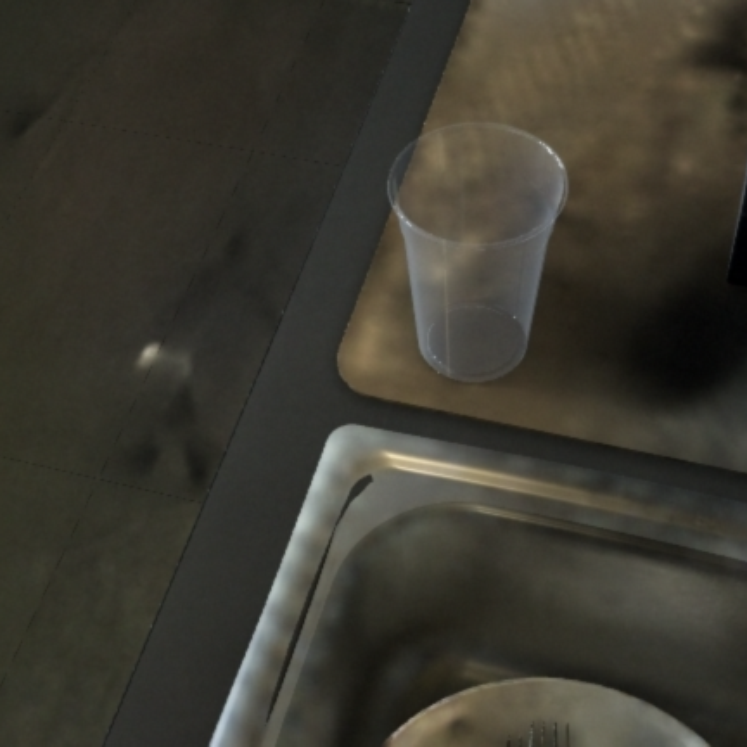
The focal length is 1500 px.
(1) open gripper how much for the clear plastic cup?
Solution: 2.9 inches
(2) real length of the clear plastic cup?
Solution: 5.2 inches
